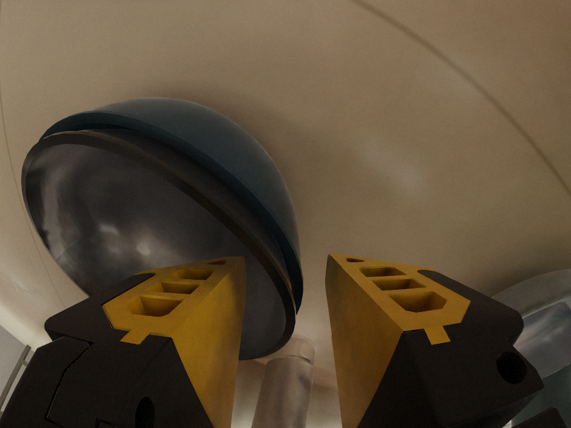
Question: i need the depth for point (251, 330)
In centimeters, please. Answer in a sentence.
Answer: The distance from the camera to point (251, 330) is 11.6 cm.

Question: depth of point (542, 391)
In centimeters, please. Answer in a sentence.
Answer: Looking through the camera, point (542, 391) is about 18.1 cm away.

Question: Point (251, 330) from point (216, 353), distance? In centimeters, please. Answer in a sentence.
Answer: Taking depth into account, point (251, 330) and point (216, 353) are 5.8 cm apart.

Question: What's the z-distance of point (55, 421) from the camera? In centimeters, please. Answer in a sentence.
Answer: Along the camera's viewing axis, point (55, 421) is 1.8 cm out.

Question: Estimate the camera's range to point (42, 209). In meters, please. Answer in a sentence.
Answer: The depth of point (42, 209) is 0.089 m.

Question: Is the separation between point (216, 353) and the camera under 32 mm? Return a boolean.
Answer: False

